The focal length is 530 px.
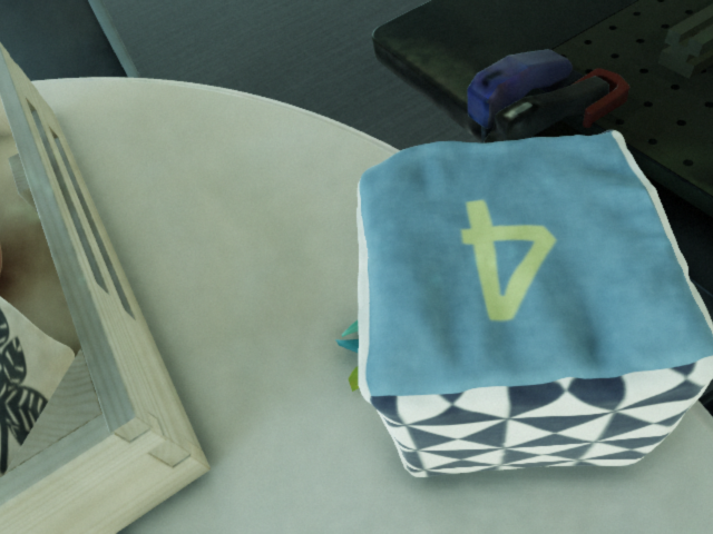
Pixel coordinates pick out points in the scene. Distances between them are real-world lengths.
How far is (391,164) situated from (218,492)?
0.446ft

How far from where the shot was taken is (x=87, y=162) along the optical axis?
13.01 inches

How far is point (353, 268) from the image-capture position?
24.5cm

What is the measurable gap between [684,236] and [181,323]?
278 mm

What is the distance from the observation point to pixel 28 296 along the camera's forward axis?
10.43 inches

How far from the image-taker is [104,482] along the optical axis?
16.9 cm

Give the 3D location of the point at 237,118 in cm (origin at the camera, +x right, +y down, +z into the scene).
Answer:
(-7.4, -9.3, 32.9)

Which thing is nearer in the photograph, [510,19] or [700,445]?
[700,445]

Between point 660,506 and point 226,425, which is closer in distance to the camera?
point 660,506

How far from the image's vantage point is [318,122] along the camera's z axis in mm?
312

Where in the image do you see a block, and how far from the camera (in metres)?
[578,347], 0.115 metres

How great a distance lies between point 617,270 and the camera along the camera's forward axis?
0.12 metres

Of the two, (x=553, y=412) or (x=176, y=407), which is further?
(x=176, y=407)

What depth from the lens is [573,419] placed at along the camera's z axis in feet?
0.41

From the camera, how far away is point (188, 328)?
242 millimetres

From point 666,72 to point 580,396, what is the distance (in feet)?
1.11

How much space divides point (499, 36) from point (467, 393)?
402 millimetres

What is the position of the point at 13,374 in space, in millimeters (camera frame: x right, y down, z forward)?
(-122, 38, 190)
